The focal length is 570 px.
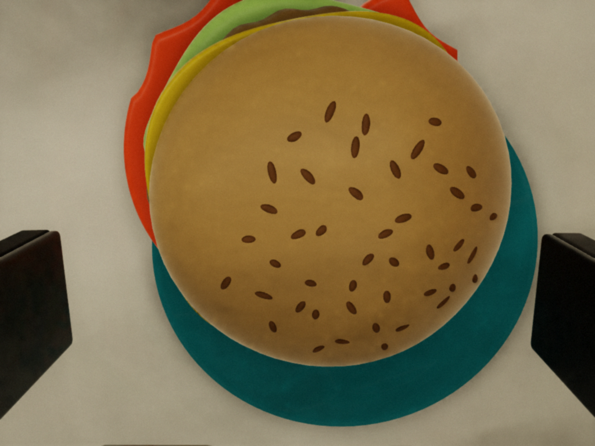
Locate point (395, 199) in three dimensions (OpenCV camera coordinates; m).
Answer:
(0.014, -0.003, 0.082)

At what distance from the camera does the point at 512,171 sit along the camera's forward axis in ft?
0.479

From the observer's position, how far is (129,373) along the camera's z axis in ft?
0.554

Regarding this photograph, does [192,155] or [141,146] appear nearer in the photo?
[192,155]

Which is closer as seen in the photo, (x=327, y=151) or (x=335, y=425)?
(x=327, y=151)

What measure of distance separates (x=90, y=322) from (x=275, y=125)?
0.354 ft

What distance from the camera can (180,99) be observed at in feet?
0.308

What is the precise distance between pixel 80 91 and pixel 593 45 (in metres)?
0.133

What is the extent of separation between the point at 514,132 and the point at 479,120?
68mm

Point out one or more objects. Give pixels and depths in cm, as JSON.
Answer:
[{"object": "toy burger", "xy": [382, 141], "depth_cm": 8.1}]

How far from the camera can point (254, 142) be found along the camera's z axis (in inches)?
3.33

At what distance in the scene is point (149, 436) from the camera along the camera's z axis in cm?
17.4

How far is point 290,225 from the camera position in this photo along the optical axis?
86 mm

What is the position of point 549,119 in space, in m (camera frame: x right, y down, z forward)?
(0.067, -0.027, 0.150)

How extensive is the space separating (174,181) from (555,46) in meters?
0.109

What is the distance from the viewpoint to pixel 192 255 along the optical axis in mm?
94

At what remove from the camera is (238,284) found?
0.093 metres
